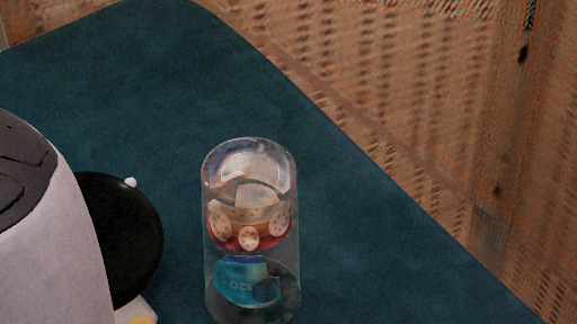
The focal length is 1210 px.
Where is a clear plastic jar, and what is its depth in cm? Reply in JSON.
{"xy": [264, 191], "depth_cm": 66.6}
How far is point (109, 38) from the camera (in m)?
0.924
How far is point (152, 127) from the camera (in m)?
0.857
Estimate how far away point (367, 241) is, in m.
0.783
